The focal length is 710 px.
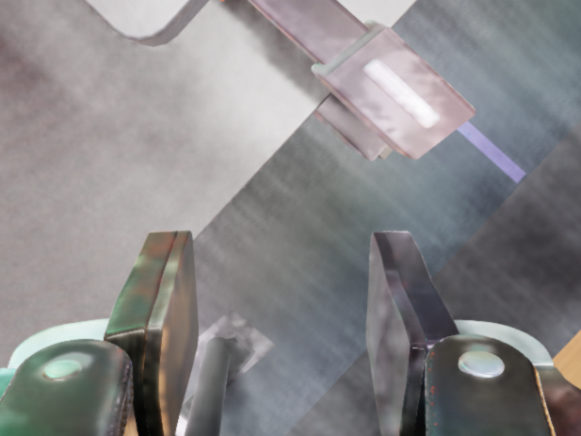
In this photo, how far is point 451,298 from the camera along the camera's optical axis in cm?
109.9

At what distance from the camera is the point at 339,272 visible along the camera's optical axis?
108.6 centimetres

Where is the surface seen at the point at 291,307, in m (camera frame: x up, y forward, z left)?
(-0.138, 1.091, -0.001)

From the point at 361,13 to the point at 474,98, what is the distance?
892 mm

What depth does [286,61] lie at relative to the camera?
208 millimetres

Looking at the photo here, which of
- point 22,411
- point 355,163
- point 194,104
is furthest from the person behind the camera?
point 355,163

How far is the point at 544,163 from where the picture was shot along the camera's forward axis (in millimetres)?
1073

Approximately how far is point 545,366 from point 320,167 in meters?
0.979

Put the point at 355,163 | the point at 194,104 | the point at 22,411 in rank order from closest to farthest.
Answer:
the point at 22,411 < the point at 194,104 < the point at 355,163

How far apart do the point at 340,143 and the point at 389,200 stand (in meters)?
0.114

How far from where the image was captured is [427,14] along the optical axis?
3.389 feet

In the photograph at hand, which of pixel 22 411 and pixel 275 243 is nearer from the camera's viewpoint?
pixel 22 411

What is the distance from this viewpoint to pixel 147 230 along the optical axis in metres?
0.214

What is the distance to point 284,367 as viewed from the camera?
1105mm

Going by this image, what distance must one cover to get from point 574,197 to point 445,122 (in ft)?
3.276

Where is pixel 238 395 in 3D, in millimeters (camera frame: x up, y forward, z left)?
(-279, 1109, 82)

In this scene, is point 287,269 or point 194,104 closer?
point 194,104

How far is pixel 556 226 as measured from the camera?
108.9 centimetres

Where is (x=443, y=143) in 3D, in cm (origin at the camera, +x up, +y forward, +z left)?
(11.2, 106.2, -23.0)

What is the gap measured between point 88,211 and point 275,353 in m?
0.915

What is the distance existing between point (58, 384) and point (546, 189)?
109.1cm

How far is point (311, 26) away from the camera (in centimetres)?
16.6

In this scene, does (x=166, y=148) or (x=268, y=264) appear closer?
(x=166, y=148)
